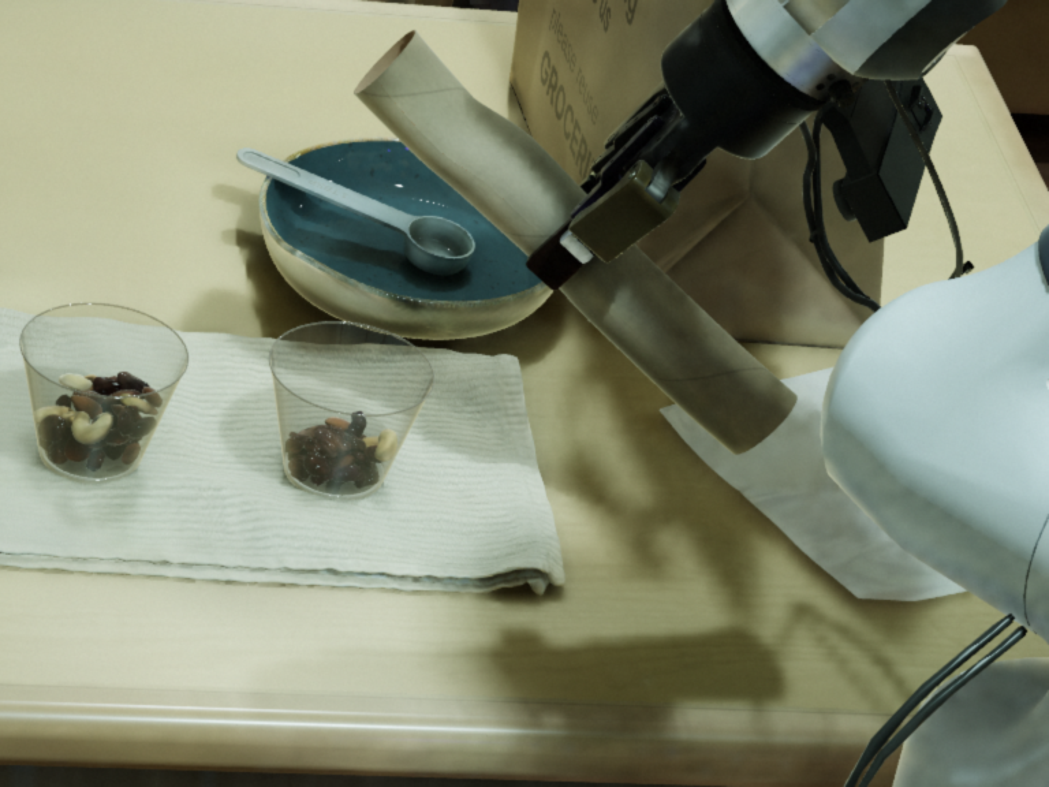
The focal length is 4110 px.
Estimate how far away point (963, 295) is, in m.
1.58
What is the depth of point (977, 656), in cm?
218.7
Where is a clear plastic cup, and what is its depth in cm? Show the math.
Location: (135, 347)
Edges: (95, 303), (126, 475)
Size in the image = √((126 - 95)² + (475 - 303)²) = 175 px
Real size ≈ 9.5 cm
Depth = focal length × real size / size in the image = 4110 × 9.5 / 175 = 223.1 cm
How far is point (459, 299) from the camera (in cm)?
238.0
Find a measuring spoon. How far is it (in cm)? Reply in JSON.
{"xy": [445, 238], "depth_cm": 242.1}
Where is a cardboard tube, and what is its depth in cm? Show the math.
Location: (460, 159)
Edges: (439, 176), (497, 113)
Size in the image = √((497 - 439)² + (176 - 113)²) = 86 px
Real size ≈ 4.5 cm
Depth = focal length × real size / size in the image = 4110 × 4.5 / 86 = 215.1 cm
